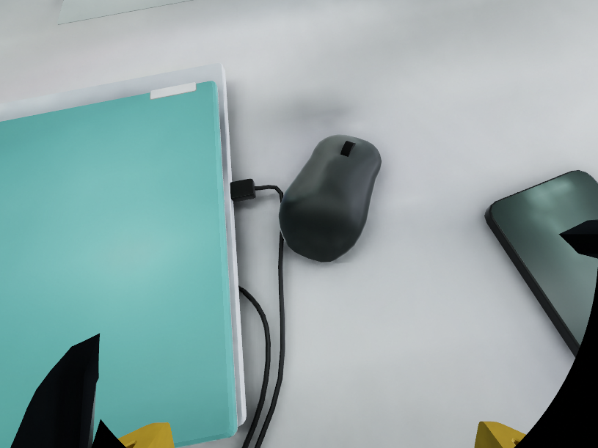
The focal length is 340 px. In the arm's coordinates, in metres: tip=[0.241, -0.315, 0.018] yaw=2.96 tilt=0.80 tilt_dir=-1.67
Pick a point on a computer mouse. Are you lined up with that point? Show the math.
Computer mouse: at (311, 204)
Where the gripper would land if lowered vertically: (338, 391)
Error right in the image ≈ -0.013 m
Error up in the image ≈ 0.104 m
Image right, in the arm's axes = (cos(yaw), sin(yaw)) = (cos(2.96), sin(2.96)) = (-0.984, 0.181)
Image up, in the arm's axes = (-sin(yaw), cos(yaw)) = (-0.181, -0.984)
Move = error right * image right + error up * image up = -0.013 * (-0.984, 0.181) + 0.104 * (-0.181, -0.984) = (-0.006, -0.105) m
Target = tip + move = (0.241, -0.315) + (-0.006, -0.105) = (0.235, -0.420) m
Distance to move = sqrt((-0.006)^2 + (-0.105)^2) = 0.105 m
Lined up (within 0.02 m)? 0.105 >= 0.02, so no
